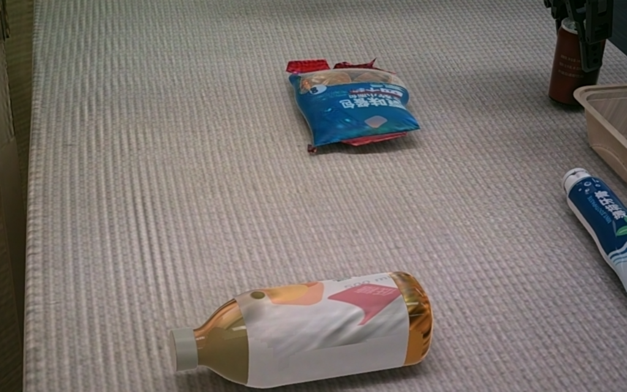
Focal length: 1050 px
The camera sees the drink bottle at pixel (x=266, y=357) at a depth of 28.6 inches.
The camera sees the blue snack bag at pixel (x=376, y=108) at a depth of 42.7 inches.
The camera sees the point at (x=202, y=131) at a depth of 43.1 inches.
